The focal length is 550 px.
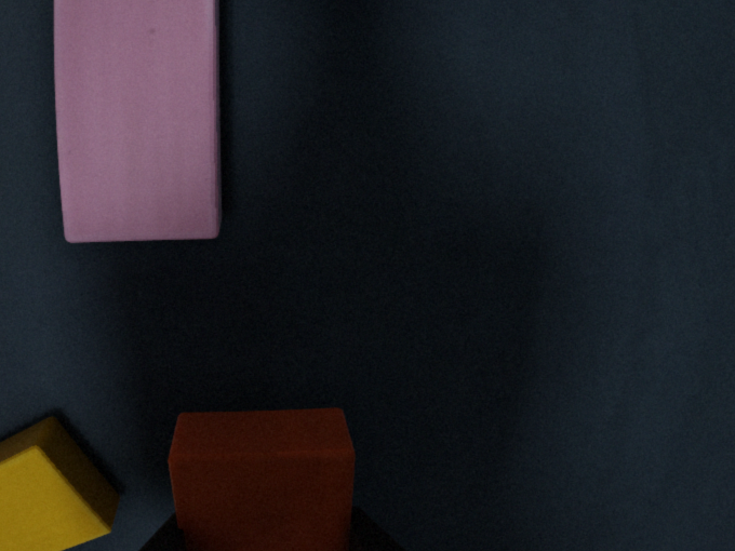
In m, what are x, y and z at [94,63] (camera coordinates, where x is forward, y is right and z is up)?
(0.084, -0.047, 0.038)

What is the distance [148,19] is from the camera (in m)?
0.08

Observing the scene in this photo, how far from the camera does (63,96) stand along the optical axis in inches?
3.32

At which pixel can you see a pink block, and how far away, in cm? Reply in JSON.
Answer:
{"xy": [159, 169], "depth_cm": 9.2}

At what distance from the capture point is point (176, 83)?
8.9cm

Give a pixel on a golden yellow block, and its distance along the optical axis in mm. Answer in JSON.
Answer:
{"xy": [56, 501], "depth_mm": 108}

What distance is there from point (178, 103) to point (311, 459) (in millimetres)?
65

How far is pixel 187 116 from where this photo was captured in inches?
3.58

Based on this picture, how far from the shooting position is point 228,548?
0.282 feet

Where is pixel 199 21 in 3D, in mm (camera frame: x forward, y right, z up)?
(86, -28, 45)

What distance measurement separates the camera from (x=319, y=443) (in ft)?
0.28

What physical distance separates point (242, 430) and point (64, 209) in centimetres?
5.2

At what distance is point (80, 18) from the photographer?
0.266 ft

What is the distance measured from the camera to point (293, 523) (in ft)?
0.28

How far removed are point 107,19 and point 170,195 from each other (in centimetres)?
3.5

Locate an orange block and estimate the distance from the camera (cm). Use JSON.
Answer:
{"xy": [269, 486], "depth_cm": 8.3}
